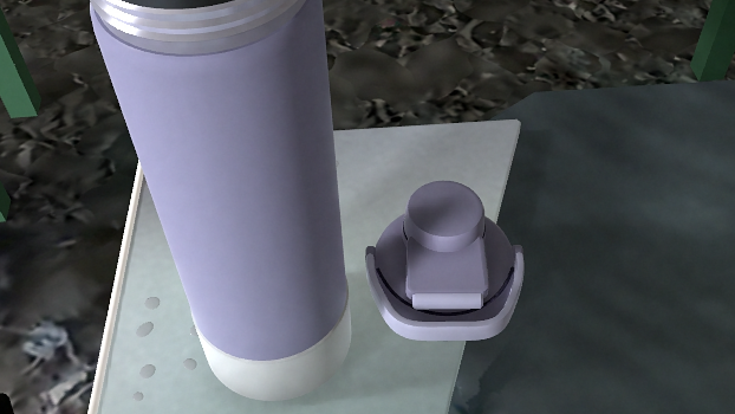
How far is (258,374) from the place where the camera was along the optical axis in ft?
1.13

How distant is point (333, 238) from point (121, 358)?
0.463ft

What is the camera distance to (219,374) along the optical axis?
0.36 m

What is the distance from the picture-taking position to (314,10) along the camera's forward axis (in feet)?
0.78

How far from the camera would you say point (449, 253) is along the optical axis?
378 millimetres

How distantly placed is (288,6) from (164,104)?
45 mm

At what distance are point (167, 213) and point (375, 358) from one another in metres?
0.14

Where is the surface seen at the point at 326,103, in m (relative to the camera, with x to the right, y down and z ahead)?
(-0.013, -0.033, 0.267)

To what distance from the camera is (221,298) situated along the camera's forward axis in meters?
0.31

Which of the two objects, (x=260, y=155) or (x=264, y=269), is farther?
(x=264, y=269)

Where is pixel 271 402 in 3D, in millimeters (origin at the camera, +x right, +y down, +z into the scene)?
(-44, 88, 369)

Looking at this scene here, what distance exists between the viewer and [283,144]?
0.829ft

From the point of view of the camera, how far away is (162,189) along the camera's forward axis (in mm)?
269

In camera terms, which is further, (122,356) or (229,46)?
(122,356)

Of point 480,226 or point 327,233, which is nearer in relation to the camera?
point 327,233

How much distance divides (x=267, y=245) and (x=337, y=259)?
48 millimetres

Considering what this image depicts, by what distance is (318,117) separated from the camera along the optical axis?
262 millimetres
